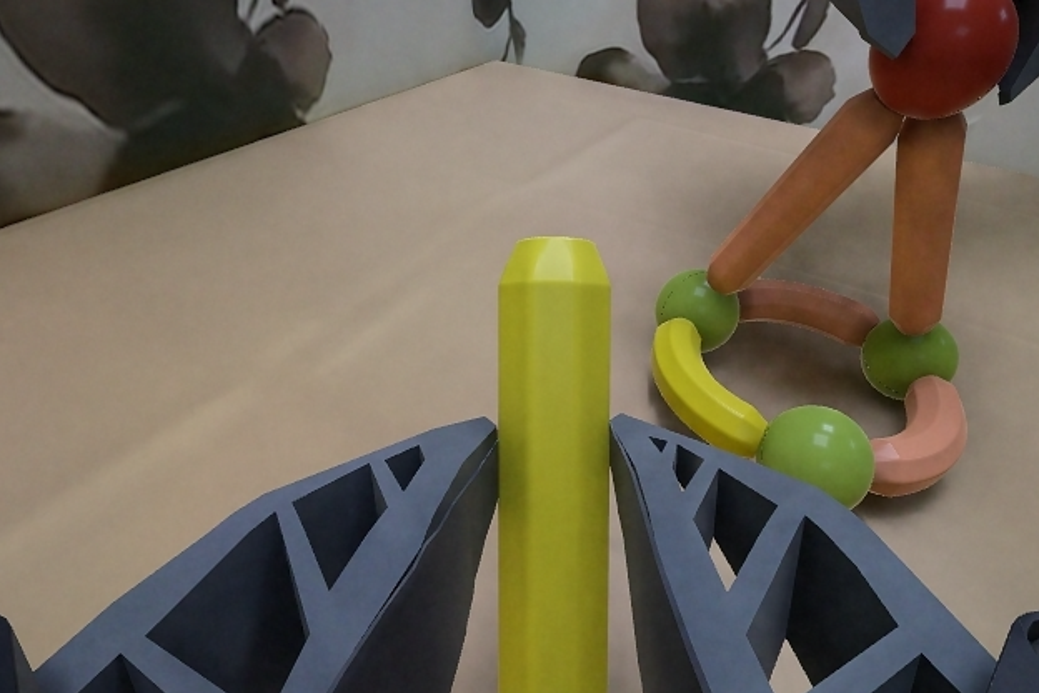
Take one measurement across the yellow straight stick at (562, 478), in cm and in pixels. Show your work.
Physical size ≈ 1.7 cm
Edges: (497, 478), (609, 478)
Size in the image = 609 - 497 = 112 px
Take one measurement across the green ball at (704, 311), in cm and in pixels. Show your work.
Physical size ≈ 3.2 cm
Edges: (663, 286), (734, 329)
Size in the image = √((734 - 663)² + (329 - 286)²) = 83 px
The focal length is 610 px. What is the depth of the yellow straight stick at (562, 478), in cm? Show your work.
Depth = focal length × physical size / size in the image = 610 × 1.7 / 112 = 9.3 cm
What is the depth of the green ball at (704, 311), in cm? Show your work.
Depth = focal length × physical size / size in the image = 610 × 3.2 / 83 = 23.5 cm
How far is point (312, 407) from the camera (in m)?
0.204
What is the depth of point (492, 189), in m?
0.366
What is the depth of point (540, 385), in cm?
8.8
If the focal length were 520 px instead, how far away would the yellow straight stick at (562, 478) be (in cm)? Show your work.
Depth = focal length × physical size / size in the image = 520 × 1.7 / 112 = 7.9 cm
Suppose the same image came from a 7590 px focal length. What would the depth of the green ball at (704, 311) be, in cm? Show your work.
Depth = focal length × physical size / size in the image = 7590 × 3.2 / 83 = 292.6 cm
